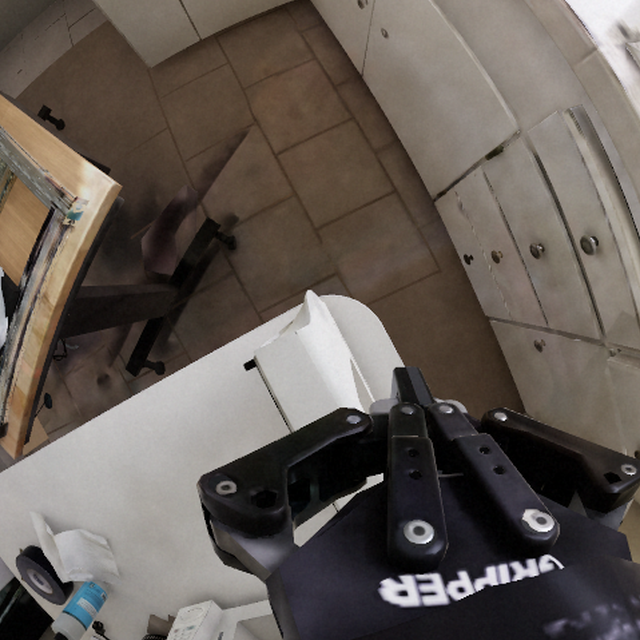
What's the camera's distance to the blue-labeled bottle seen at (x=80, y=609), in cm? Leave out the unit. 46.9
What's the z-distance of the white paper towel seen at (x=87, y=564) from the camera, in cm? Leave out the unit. 55.7
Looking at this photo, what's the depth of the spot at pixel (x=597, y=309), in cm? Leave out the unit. 54.4
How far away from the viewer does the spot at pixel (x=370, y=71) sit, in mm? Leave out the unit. 1001
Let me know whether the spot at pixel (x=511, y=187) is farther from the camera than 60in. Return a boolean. false
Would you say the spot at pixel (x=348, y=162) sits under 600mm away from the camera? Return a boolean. false
